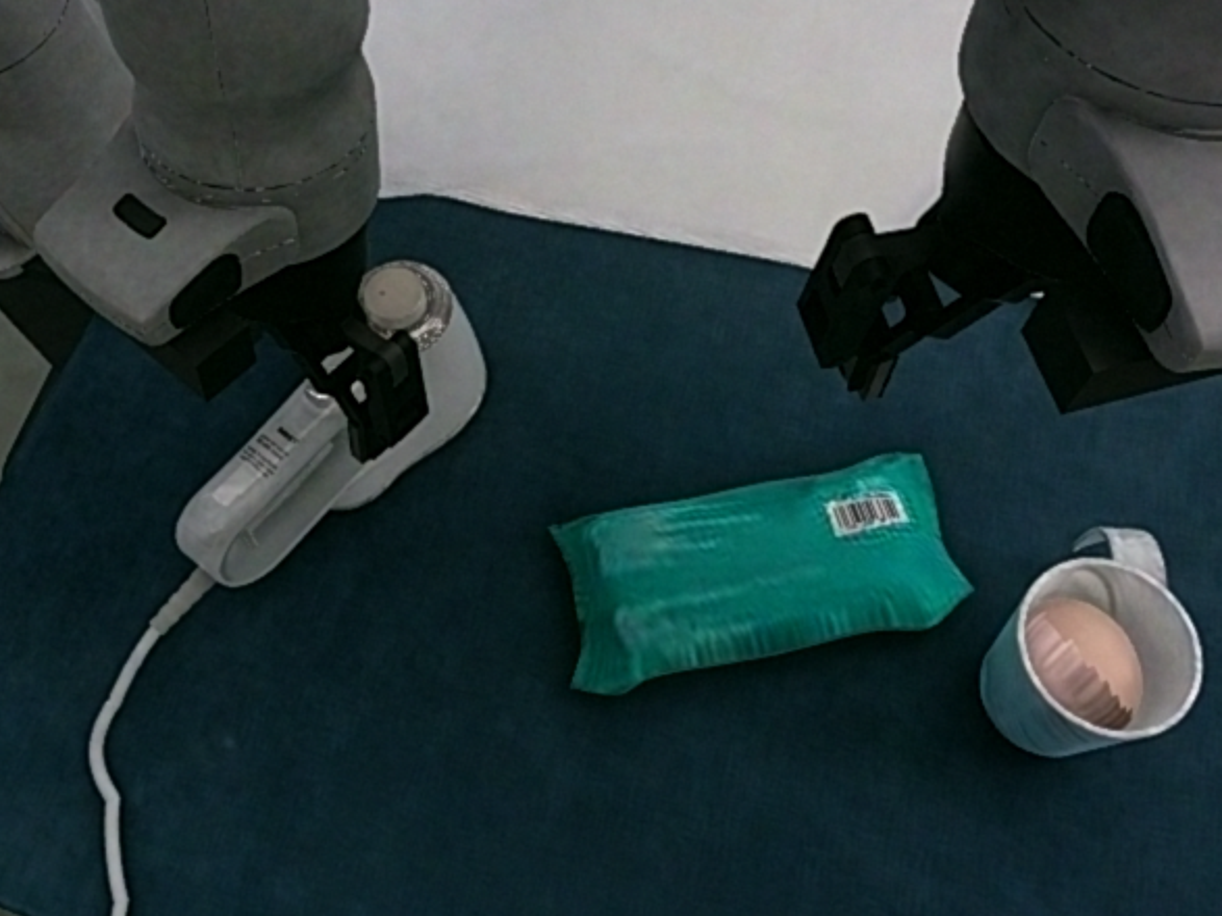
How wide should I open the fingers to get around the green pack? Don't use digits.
Eighty-eight millimetres

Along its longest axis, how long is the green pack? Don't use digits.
One hundred ninety-three millimetres

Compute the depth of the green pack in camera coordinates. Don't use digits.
Six hundred thirty millimetres

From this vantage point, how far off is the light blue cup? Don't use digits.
Five hundred sixty-one millimetres

